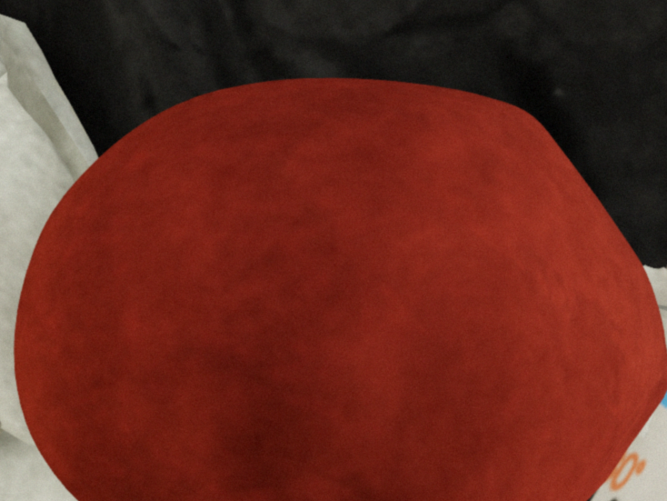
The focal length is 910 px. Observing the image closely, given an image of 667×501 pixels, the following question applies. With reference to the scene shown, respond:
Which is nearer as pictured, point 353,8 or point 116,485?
point 116,485

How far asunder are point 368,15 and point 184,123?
0.148 metres

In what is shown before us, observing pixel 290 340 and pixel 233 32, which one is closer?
pixel 290 340

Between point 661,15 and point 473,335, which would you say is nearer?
point 473,335

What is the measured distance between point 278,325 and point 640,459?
10.3 centimetres

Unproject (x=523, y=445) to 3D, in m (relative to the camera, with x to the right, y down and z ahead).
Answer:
(0.021, 0.022, 0.101)

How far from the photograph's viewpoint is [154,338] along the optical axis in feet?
0.294

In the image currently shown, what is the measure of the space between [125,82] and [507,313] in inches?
6.67

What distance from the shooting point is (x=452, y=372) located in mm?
92

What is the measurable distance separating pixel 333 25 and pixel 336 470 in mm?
168

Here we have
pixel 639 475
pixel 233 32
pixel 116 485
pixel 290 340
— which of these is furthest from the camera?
pixel 233 32

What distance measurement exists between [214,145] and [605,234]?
45mm

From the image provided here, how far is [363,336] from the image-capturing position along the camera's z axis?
0.087 metres

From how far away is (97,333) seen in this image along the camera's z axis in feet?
0.315

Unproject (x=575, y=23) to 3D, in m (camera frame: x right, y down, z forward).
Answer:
(0.063, -0.059, 0.246)

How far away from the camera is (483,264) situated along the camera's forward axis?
8.9 centimetres

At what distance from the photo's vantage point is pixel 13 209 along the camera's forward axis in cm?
15.5

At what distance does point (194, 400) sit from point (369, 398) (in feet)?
0.060

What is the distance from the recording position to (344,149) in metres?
0.092

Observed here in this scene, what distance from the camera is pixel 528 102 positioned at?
0.795 ft

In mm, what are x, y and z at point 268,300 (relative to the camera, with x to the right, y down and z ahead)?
(-6, 5, 85)

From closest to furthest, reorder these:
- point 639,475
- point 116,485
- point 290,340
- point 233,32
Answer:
point 290,340 → point 116,485 → point 639,475 → point 233,32

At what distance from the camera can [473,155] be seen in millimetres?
95
